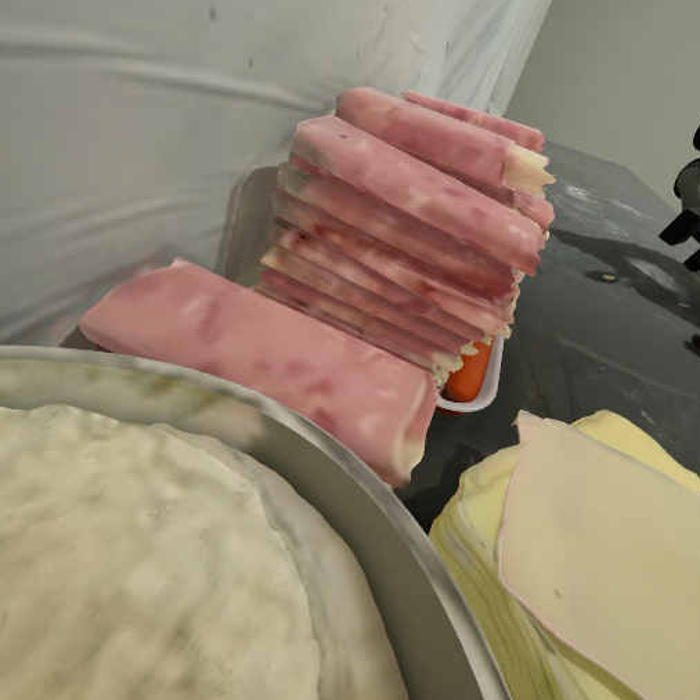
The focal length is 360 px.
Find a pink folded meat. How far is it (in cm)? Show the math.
Position in the image: (443, 132)
Edge pixels: (337, 96), (553, 183)
Span in pixels = √((553 - 337)² + (183 - 96)²) = 233 px
True span ≈ 12.9 cm
Depth = focal length × true span / span in pixels = 360 × 12.9 / 233 = 19.9 cm
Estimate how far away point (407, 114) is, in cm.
20.2
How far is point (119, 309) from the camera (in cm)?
12.4
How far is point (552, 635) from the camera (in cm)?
12.1
